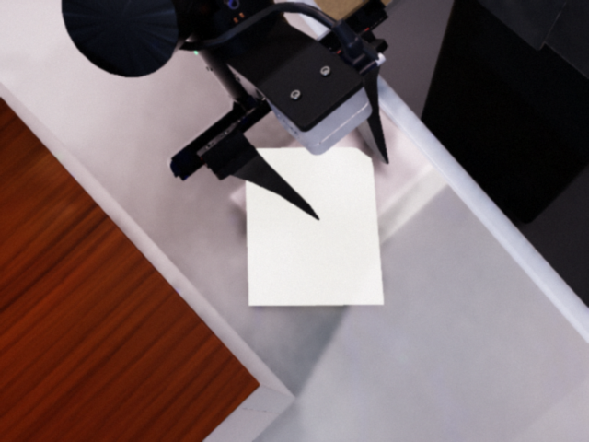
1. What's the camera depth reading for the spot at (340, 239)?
0.460 m.
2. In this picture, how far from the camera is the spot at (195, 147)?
0.423 m.
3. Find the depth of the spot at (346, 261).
0.455 m.
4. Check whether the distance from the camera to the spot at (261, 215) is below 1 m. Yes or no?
Yes.
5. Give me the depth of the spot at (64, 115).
0.502 m.
